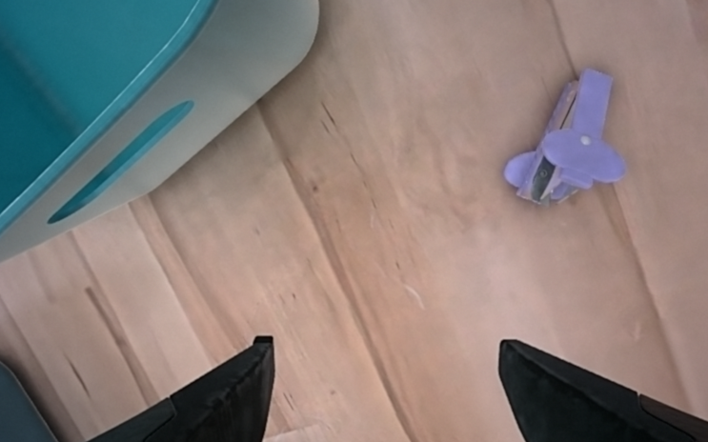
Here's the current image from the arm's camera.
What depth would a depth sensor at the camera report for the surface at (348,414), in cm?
22.9
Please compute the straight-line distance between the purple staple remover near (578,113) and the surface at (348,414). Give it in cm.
19.2
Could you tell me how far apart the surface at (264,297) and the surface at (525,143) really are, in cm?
15.5
